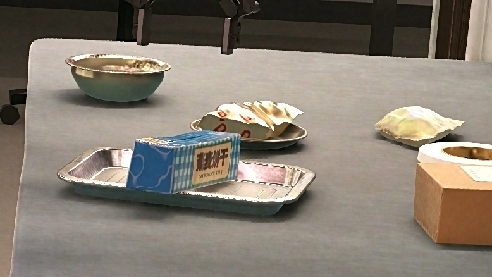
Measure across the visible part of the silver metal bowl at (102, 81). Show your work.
Real span ≈ 11.1 cm
Opposite edges: (72, 74), (162, 80)
Span in the image = sqrt((162 - 72)^2 + (80 - 74)^2) = 90 px
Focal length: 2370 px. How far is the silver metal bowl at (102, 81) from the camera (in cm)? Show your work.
Distance = focal length * real span / span in the image = 2370 * 11.1 / 90 = 292.3 cm
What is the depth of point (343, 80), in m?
3.162
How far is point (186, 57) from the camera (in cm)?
325.4
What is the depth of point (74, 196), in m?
2.404
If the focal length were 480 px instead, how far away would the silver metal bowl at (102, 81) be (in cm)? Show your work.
Distance = focal length * real span / span in the image = 480 * 11.1 / 90 = 59.2 cm
